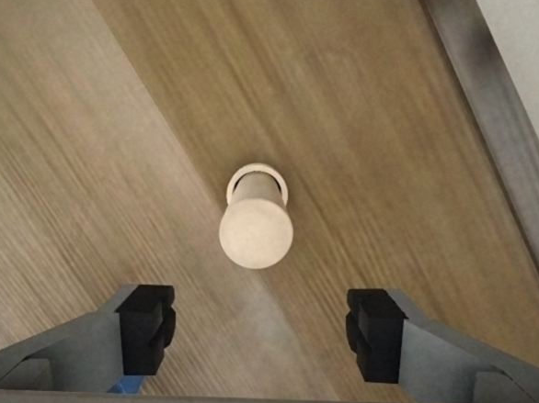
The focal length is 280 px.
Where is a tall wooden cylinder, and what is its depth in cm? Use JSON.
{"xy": [257, 208], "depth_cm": 10.8}
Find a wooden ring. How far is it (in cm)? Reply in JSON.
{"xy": [243, 170], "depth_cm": 18.1}
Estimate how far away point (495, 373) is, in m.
0.05
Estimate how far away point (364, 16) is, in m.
0.18
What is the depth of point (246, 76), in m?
0.18
